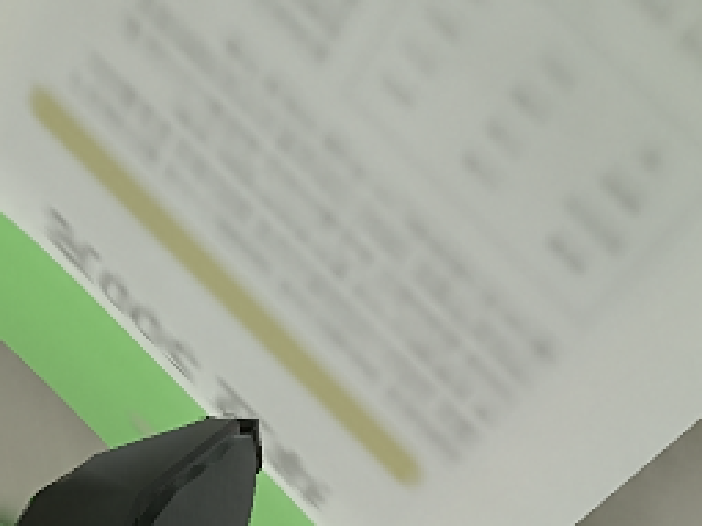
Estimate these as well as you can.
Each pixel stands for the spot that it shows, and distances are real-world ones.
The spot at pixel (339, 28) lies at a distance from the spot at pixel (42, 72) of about 6.1 centimetres.
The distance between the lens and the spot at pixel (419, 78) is 14.3 centimetres.
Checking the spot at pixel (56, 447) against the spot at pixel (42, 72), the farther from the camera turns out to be the spot at pixel (56, 447).
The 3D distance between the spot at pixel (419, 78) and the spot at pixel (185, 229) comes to 5.4 centimetres.
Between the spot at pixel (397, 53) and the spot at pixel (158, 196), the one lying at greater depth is the spot at pixel (158, 196).
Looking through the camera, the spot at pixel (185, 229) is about 17.9 centimetres away.
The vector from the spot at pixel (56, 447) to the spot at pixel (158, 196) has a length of 12.7 centimetres.
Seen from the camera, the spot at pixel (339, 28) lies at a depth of 14.7 centimetres.
